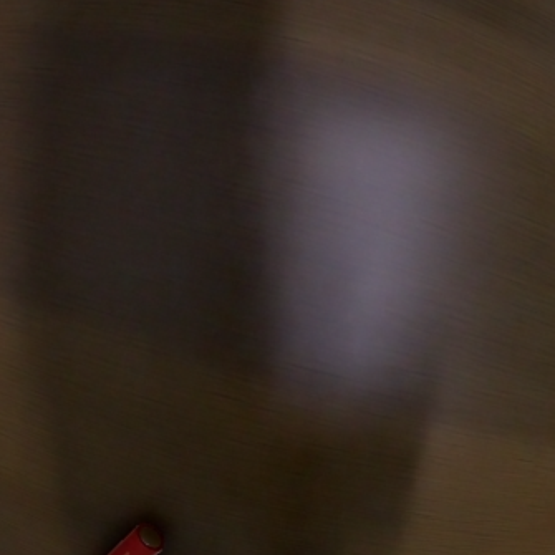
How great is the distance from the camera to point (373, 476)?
0.363ft

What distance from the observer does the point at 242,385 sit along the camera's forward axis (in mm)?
108

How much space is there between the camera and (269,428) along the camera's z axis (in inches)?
4.30

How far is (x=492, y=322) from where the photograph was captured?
0.105 metres

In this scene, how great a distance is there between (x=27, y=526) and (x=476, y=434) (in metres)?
0.148

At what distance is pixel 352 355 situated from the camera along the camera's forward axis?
107mm

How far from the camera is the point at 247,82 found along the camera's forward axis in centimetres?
9.9

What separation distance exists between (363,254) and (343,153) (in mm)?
25

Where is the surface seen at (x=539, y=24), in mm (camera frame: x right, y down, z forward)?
(72, -73, 95)

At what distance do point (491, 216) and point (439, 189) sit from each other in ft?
0.051

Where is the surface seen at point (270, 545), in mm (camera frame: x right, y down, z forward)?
(-2, 80, 114)

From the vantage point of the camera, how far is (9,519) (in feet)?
0.380

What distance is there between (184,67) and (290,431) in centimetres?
9.6

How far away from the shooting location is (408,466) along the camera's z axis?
0.361ft

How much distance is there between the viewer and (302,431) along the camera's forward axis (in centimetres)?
10.9

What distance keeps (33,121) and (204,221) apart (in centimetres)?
5.6

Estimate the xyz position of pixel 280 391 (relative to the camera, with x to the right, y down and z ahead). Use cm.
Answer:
(0.1, 2.9, 10.8)

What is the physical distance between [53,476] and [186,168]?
0.099 meters
